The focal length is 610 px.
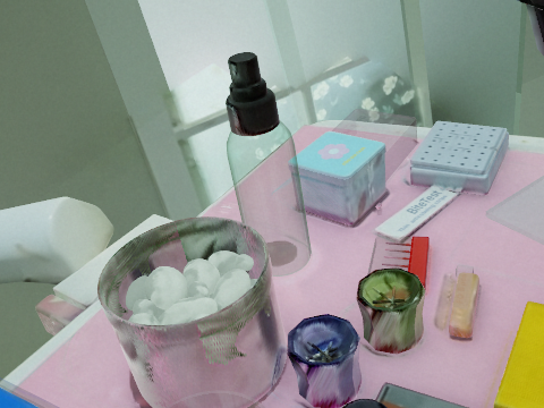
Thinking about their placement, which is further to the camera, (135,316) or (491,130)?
(491,130)

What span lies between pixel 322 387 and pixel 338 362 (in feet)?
0.054

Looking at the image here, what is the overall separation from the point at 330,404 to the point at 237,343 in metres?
0.049

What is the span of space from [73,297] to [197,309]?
0.149m

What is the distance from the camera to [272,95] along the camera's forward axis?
0.983 feet

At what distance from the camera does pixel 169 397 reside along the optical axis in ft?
0.863

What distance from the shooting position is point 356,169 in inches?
14.19

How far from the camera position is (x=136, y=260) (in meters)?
0.296

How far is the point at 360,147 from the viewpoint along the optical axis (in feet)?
1.252

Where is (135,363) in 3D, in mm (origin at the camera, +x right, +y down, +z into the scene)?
(-58, 67, 262)

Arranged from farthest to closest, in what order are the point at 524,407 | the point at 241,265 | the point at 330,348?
1. the point at 241,265
2. the point at 330,348
3. the point at 524,407

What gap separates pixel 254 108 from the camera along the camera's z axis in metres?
0.293

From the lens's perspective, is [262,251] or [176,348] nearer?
[176,348]

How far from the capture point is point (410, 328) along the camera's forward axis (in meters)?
0.278

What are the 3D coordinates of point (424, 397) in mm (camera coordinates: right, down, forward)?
(64, 81, 254)

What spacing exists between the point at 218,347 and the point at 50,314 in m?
0.174

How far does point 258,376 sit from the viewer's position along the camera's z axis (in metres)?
0.268
